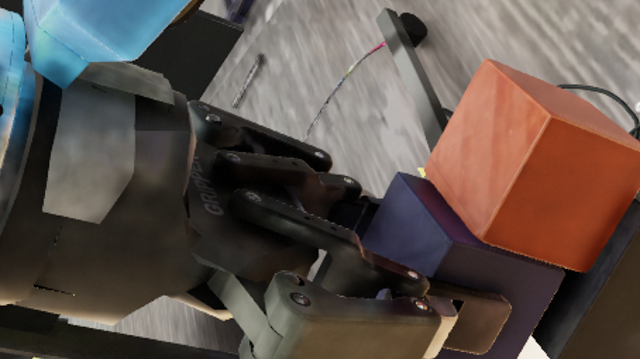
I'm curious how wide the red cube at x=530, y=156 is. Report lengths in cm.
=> Approximately 6.9 cm.
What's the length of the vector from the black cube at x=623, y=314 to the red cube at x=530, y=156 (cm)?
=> Approximately 7.9 cm.
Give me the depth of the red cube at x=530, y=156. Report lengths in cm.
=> Approximately 33.1 cm.
